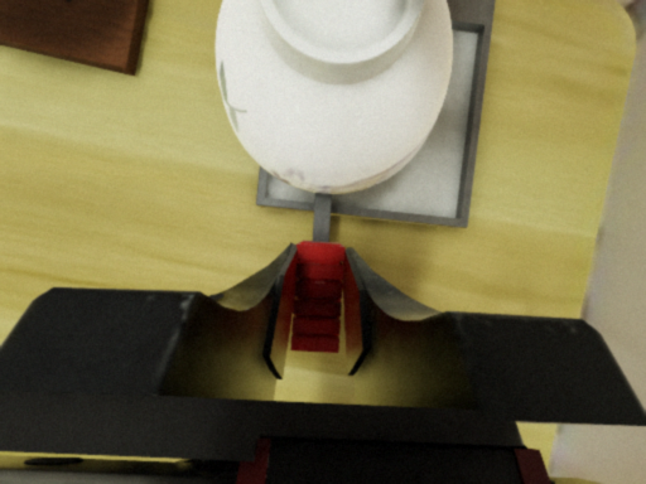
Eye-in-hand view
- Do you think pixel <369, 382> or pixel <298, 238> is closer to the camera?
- Closer: pixel <369, 382>
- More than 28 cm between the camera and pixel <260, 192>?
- no
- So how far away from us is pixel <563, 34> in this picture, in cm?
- It's roughly 19.6 cm from the lens.
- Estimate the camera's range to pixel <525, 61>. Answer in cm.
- Somewhere near 19.6 cm.
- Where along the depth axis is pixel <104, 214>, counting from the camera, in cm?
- Maybe 18.9 cm.
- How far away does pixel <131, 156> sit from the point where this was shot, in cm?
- Its depth is about 18.8 cm.
